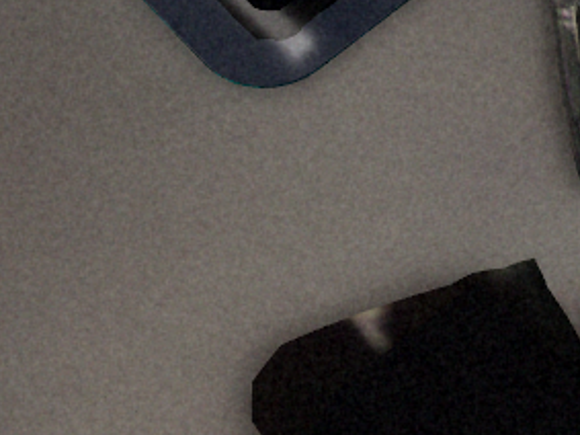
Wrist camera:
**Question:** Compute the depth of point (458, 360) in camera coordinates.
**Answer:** About 21.8 centimetres

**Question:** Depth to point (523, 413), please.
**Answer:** About 20.8 centimetres

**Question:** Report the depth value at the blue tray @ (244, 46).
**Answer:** About 27.2 centimetres

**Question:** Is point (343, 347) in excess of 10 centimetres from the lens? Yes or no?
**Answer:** Yes

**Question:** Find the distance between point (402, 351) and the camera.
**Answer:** About 22.1 centimetres

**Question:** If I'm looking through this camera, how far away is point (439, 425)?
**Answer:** About 20.9 centimetres

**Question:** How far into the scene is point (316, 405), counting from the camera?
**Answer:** About 21.7 centimetres

